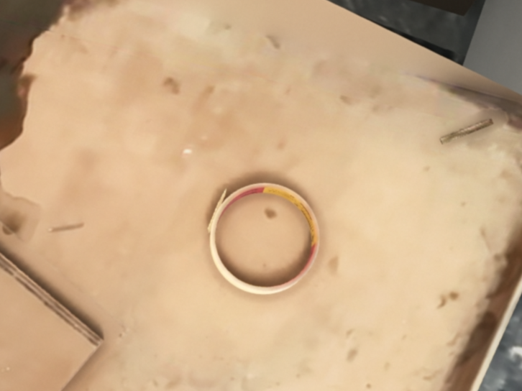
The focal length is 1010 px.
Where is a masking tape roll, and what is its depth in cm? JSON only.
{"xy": [296, 200], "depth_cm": 81.1}
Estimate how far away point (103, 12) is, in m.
0.846
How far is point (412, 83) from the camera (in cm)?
85.9
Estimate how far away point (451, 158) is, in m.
0.849
